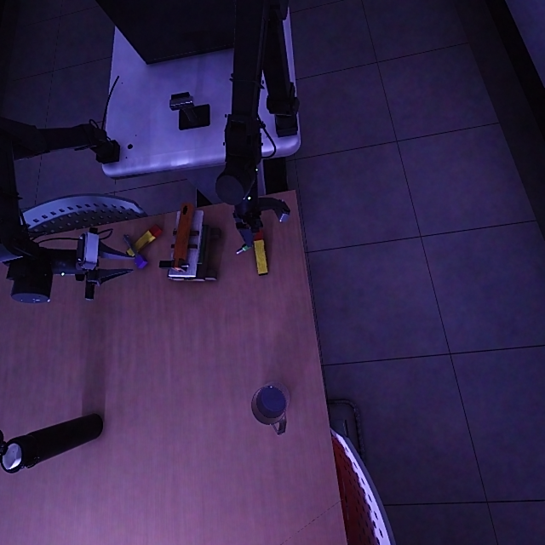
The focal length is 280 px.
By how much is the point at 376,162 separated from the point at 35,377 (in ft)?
5.892

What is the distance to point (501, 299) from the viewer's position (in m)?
1.358

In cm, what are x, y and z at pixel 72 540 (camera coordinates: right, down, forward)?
(-49.3, 66.1, 69.4)

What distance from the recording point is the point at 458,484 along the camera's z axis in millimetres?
1209

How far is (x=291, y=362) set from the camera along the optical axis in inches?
28.26

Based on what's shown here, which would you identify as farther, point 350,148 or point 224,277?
point 350,148

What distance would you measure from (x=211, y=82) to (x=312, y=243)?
2.911 feet

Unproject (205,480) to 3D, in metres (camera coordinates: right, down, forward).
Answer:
(-0.162, 0.505, 0.681)

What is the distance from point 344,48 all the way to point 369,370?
2.024 metres

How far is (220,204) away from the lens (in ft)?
2.822

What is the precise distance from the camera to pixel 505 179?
58.85 inches

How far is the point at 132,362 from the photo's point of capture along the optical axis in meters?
0.781

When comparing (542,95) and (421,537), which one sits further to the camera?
(542,95)

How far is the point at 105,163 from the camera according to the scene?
975 mm

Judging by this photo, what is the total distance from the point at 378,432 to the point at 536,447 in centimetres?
64.6

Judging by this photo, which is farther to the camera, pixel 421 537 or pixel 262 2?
pixel 421 537

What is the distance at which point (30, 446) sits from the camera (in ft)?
1.851

